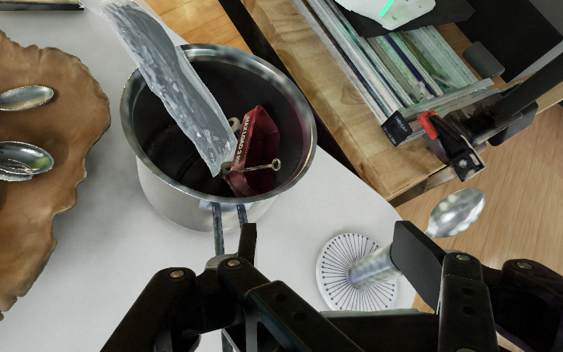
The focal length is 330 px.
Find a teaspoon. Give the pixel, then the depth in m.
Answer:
(451, 223), 0.273 m

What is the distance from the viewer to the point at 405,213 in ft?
4.695

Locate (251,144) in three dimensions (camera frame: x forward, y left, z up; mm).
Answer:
(352, 31, 33)

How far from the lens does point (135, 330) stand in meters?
0.080

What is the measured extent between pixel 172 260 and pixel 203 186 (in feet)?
0.288

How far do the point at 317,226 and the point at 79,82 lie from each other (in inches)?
11.72

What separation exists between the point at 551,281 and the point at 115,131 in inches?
15.26

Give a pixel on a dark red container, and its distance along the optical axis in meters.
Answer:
[260, 133], 0.374 meters

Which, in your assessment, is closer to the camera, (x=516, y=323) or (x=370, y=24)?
(x=516, y=323)

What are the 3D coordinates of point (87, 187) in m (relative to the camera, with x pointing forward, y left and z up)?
(0.328, 0.195, -0.013)

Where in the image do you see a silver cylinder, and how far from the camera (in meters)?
[367, 276], 0.330 meters

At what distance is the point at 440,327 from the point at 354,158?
40.4 cm

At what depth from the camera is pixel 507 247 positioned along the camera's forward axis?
5.036 feet

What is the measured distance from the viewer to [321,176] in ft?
1.419

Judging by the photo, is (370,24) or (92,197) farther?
(370,24)

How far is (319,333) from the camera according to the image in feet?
0.241

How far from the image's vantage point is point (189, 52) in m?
0.322

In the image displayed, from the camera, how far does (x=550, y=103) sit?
2.350 feet

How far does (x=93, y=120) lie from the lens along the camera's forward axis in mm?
324
